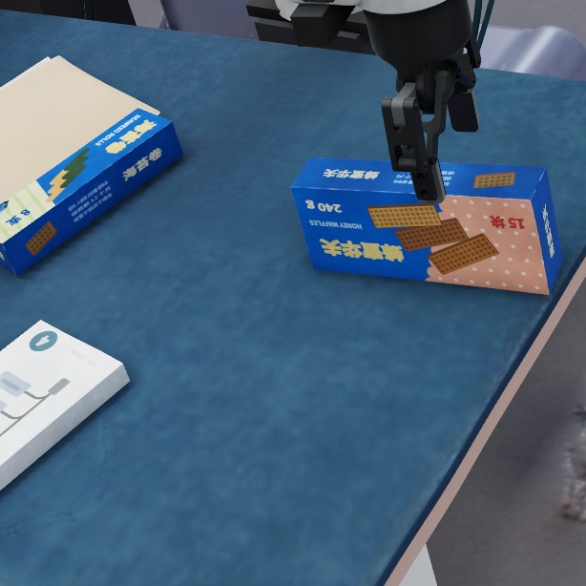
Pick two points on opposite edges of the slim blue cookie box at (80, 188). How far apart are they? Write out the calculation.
True size ≈ 6.8 cm
Opposite edges: (61, 161), (99, 216)
Size in the image = √((99 - 61)² + (216 - 161)²) = 67 px
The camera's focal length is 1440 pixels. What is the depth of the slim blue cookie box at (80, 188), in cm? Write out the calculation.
Distance = focal length · true size / size in the image = 1440 · 6.8 / 67 = 146.1 cm
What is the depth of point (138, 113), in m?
1.43
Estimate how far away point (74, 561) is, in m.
1.03
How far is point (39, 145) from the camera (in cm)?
148.8
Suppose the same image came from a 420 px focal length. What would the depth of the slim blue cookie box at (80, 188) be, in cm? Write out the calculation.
Distance = focal length · true size / size in the image = 420 · 6.8 / 67 = 42.6 cm
